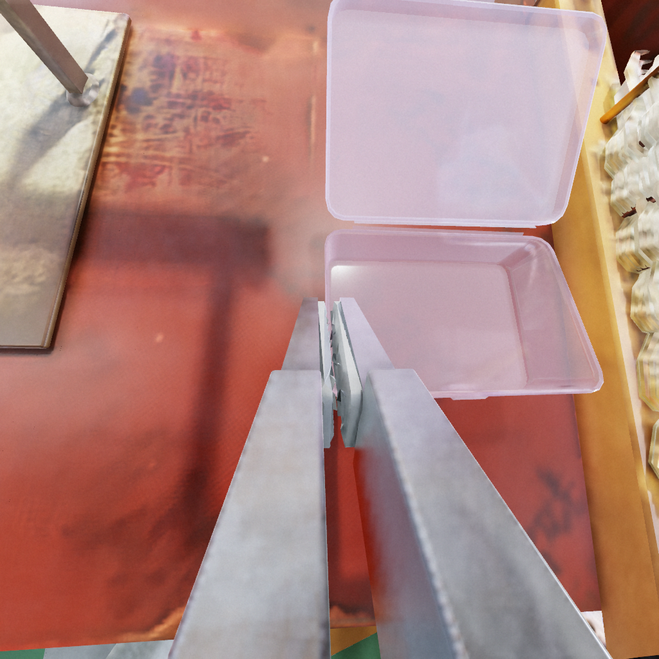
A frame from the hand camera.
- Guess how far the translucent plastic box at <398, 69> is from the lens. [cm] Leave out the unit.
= 7.1
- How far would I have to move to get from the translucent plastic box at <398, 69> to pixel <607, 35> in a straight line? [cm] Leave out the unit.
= 18.0
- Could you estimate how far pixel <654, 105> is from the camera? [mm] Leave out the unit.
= 97
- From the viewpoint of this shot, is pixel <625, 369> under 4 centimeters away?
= No
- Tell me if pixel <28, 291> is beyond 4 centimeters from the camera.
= Yes
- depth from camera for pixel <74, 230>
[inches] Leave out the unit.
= 4.1
